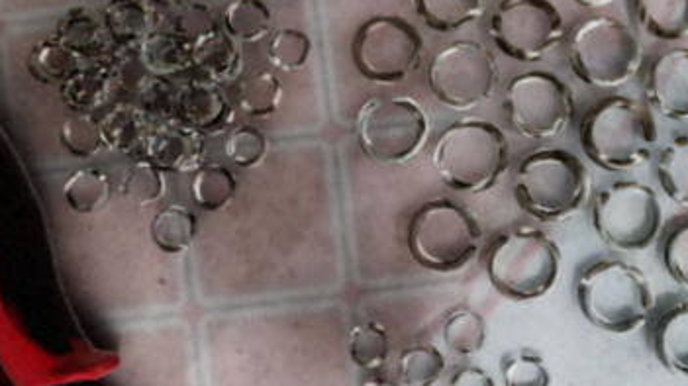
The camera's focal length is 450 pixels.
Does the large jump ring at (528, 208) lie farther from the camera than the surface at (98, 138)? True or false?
False
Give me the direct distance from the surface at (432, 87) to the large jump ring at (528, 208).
1.3 in
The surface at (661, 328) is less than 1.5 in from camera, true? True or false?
False
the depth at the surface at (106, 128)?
4.3 in
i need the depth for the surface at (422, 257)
3.8 in
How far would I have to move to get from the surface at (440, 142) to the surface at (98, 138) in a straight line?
3.0 in
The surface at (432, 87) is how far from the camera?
3.8 in
